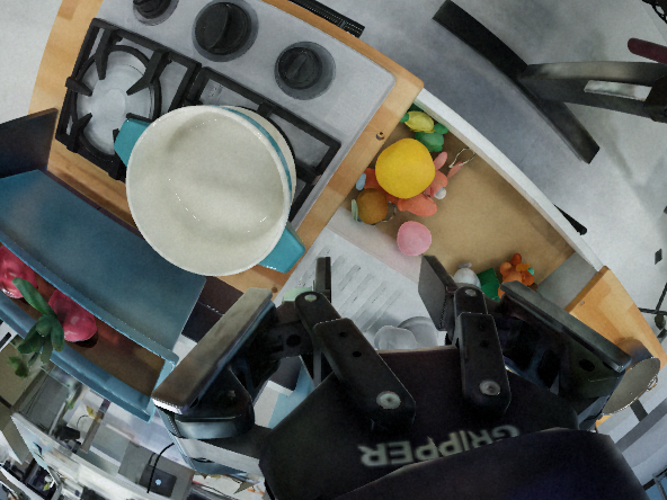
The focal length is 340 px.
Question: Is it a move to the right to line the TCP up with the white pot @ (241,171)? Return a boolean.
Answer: false

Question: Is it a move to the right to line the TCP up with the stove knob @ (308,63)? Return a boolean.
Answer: false

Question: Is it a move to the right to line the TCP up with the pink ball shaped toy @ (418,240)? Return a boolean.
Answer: true

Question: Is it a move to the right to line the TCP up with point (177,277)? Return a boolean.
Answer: false

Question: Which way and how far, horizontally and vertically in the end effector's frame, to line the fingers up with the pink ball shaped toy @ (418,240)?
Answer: right 8.9 cm; down 5.9 cm

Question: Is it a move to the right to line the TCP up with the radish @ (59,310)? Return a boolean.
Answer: false

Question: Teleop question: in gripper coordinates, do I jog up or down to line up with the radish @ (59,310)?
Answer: down

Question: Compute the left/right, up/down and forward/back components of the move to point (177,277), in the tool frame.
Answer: left 15.1 cm; down 5.4 cm; forward 9.6 cm

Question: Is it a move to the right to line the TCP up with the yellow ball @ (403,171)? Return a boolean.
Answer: true

